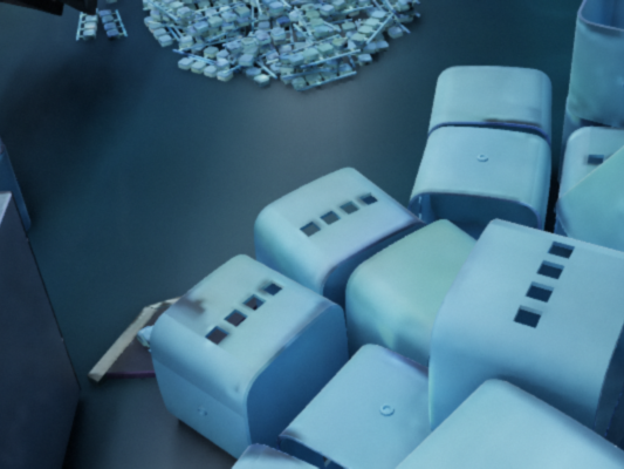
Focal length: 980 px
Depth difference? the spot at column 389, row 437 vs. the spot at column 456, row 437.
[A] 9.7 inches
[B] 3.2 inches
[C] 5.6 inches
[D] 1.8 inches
[B]

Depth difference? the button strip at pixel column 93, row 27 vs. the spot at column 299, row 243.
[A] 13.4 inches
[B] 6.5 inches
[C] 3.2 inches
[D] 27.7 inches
[A]

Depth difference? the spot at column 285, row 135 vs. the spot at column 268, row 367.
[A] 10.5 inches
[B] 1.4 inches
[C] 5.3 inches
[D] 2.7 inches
[A]

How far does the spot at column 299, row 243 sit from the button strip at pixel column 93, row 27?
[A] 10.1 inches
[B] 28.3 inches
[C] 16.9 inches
[C]

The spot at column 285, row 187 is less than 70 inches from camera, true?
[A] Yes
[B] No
[A]

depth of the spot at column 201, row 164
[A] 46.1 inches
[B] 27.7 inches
[B]

